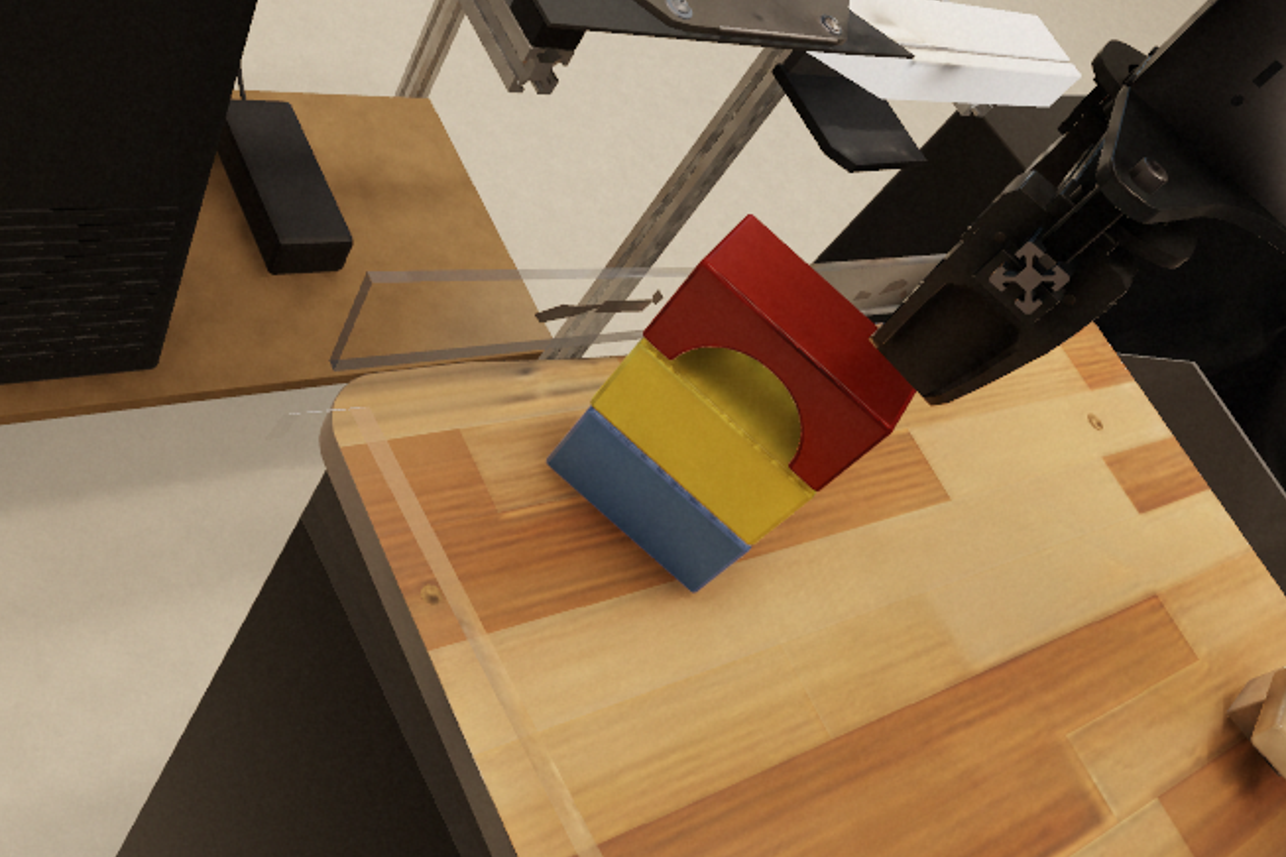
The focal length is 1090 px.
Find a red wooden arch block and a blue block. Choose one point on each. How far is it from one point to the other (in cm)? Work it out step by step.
Red wooden arch block: at (813, 354), depth ≈ 25.3 cm
Blue block: at (590, 468), depth ≈ 31.0 cm
Gap in the image plane ≈ 5.4 cm
Depth gap = 31.0 − 25.3 = 5.7 cm
Distance = √(gap in the image plane² + depth gap²) = √(5.4² + 5.7²) = 7.9 cm
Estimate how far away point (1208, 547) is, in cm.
46.4
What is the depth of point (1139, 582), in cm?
42.8
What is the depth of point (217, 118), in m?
0.54
